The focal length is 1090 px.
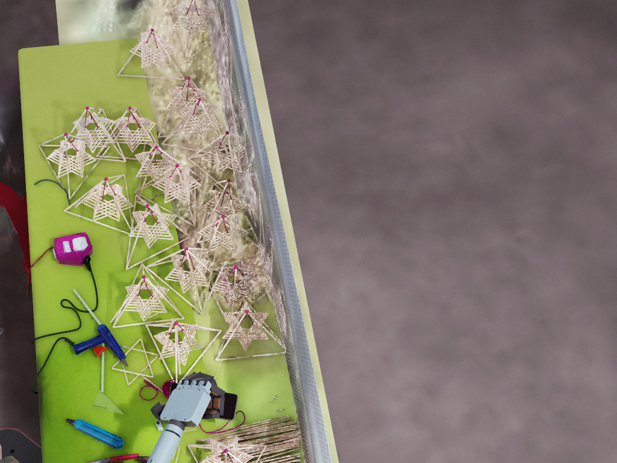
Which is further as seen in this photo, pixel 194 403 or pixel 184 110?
pixel 184 110

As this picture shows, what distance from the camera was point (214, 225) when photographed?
2.963 metres

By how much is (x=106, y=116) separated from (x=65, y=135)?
9.95 inches

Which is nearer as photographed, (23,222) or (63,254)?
(63,254)

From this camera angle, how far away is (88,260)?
2.963m

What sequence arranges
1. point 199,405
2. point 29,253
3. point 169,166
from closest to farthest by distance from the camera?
point 199,405 < point 169,166 < point 29,253

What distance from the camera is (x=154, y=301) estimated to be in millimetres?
2865

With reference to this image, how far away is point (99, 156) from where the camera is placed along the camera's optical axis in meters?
3.135

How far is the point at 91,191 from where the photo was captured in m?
2.961

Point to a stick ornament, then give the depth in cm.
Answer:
[191,108], 307.2 cm

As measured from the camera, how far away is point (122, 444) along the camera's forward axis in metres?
2.755

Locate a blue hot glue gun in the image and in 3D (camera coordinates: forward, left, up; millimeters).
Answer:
(78, 347), at (2849, 602, -304)

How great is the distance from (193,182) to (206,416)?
0.715 metres

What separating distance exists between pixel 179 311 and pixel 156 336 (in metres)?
0.131

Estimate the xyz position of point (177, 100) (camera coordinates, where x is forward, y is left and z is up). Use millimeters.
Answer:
(3110, 375, 375)

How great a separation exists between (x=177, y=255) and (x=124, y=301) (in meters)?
0.193

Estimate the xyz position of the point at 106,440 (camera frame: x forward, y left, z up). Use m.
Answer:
(2.755, 0.512, -0.530)

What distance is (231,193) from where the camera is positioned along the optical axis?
3051 millimetres

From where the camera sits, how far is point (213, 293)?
9.789 feet
